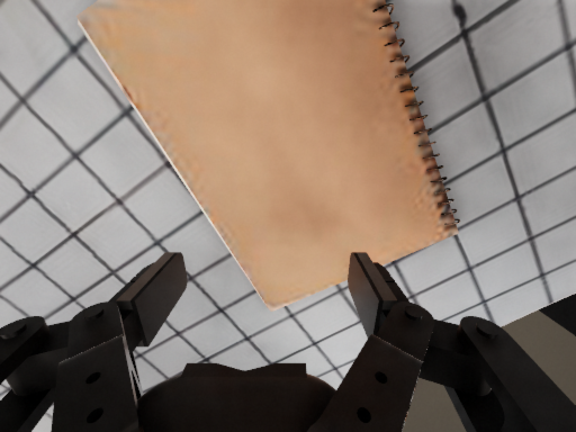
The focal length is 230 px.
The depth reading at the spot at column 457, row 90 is 14 cm.
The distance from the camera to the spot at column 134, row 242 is 17 cm.
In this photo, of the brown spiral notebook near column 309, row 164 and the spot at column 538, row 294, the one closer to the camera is the brown spiral notebook near column 309, row 164.
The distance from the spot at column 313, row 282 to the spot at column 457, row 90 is 16 cm.
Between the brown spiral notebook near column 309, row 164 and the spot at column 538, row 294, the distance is 23 cm.
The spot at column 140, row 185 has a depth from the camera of 16 cm.
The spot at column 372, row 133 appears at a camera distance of 14 cm.
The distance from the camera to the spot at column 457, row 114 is 15 cm.
